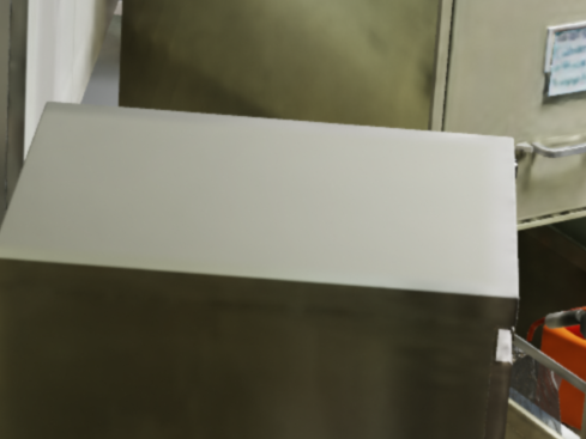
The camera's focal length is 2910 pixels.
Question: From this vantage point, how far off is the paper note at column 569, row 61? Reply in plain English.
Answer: I'd estimate 3.27 metres.

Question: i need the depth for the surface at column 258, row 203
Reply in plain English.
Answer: The depth is 2.74 metres.

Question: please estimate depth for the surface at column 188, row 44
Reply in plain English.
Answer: Estimated at 3.65 metres.

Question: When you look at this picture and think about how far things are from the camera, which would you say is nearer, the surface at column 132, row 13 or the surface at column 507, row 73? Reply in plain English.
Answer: The surface at column 507, row 73 is the nearer one.

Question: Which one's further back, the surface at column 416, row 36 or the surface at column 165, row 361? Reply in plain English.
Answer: The surface at column 416, row 36 sits farther back.

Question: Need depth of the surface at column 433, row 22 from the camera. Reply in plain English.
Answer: Close to 3.16 metres.

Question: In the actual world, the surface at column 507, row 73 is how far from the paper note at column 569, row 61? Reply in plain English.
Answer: Best guess: 0.08 metres.

